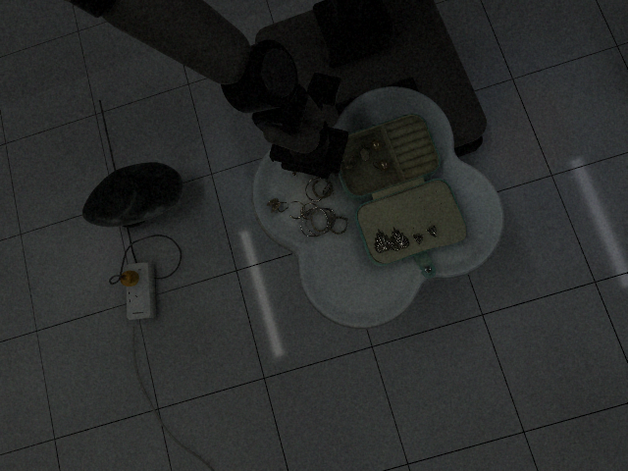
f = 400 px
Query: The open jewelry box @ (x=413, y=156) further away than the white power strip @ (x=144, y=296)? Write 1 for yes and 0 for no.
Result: 0
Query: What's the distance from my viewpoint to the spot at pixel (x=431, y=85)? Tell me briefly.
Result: Looks like 97.9 cm.
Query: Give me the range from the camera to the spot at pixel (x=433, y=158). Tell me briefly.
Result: Depth: 65.1 cm.
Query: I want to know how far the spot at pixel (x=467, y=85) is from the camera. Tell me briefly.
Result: Somewhere near 97.6 cm.
